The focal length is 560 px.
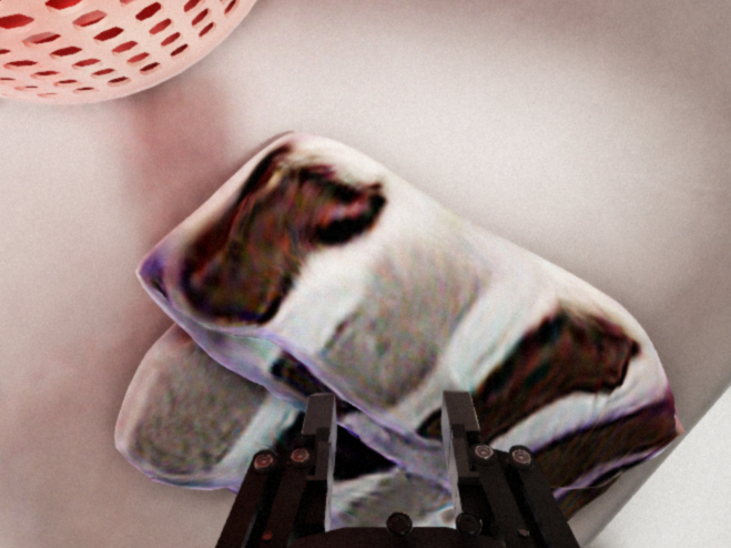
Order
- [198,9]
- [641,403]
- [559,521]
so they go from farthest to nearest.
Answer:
[641,403] → [198,9] → [559,521]

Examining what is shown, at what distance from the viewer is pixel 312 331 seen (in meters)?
0.19

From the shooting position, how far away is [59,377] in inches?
9.36

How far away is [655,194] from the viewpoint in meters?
0.25

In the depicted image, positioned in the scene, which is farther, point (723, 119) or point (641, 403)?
point (723, 119)

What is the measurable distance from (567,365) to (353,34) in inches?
6.27

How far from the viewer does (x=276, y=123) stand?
240mm

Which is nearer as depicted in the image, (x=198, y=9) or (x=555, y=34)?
(x=198, y=9)

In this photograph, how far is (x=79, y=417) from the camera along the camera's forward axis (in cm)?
23.8

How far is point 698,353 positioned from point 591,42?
14.6 centimetres

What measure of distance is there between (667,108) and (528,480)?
0.619ft

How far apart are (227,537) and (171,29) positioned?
15.8 cm

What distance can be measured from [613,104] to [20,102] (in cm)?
25.3

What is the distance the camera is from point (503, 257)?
21.1cm

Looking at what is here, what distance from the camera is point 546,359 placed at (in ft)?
0.66

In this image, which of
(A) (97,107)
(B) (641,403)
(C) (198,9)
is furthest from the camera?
(A) (97,107)

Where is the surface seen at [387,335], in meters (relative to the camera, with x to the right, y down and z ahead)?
(0.008, 0.021, 0.195)

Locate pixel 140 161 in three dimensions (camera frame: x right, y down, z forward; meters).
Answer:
(-0.095, -0.047, 0.238)

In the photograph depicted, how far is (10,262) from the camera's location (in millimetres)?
236

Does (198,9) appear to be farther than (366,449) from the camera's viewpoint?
No

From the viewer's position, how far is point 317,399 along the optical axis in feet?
0.57

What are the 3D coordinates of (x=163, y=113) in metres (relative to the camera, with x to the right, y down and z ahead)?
(-0.085, -0.067, 0.238)

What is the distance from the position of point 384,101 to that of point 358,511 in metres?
0.17
